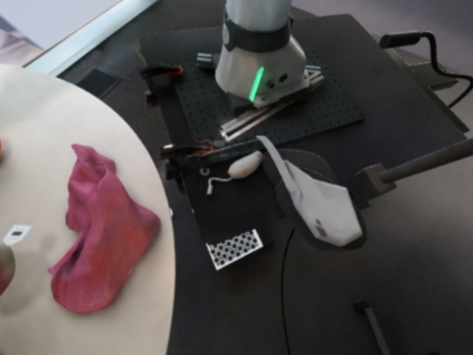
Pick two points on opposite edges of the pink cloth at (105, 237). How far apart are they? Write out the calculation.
True size: about 19.9 cm
Endpoints: (91, 312), (117, 176)
Apparent size = sqrt((117 - 91)^2 + (312 - 176)^2) = 138 px
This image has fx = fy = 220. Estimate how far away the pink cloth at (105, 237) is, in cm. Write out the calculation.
Distance from the camera = focal length * true size / apparent size = 220 * 19.9 / 138 = 31.7 cm
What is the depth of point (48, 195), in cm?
39.2
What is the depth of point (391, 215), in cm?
129.2
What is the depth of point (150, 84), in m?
0.549
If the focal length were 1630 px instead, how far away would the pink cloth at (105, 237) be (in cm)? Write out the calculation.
Distance from the camera = focal length * true size / apparent size = 1630 * 19.9 / 138 = 235.1 cm
